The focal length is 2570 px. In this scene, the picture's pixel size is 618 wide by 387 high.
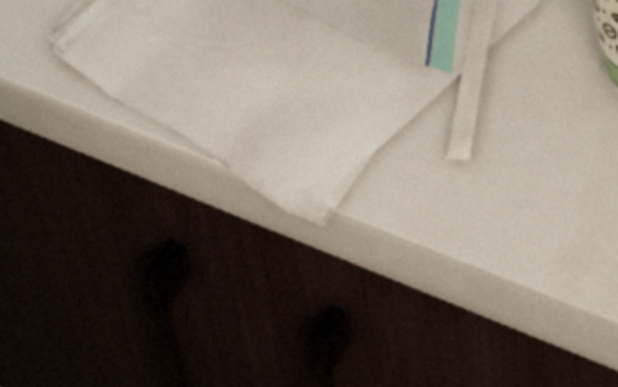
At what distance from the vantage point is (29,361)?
1.647m

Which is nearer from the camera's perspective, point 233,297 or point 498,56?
point 498,56

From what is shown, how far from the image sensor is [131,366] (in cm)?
157.0

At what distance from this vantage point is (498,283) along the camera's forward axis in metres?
1.258

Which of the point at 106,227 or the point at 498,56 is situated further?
the point at 106,227

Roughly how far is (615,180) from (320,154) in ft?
0.491

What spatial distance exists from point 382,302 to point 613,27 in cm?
19.8

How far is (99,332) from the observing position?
156.0cm

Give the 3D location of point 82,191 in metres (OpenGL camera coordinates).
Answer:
(-0.126, 0.001, -1.437)

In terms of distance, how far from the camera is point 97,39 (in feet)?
4.509

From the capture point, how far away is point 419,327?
1.348 meters

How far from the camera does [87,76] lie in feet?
4.465

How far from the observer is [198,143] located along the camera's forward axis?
1325 millimetres

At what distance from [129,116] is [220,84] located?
0.164 feet

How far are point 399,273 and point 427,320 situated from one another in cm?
4.7

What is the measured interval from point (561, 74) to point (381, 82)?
93 mm

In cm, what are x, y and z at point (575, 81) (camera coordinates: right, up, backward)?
(13.7, 5.8, -132.4)

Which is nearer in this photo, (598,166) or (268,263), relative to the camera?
(598,166)

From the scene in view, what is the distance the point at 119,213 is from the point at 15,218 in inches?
3.93

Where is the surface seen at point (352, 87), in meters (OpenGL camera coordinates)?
(0.023, 0.055, -1.335)

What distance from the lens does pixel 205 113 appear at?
52.61 inches
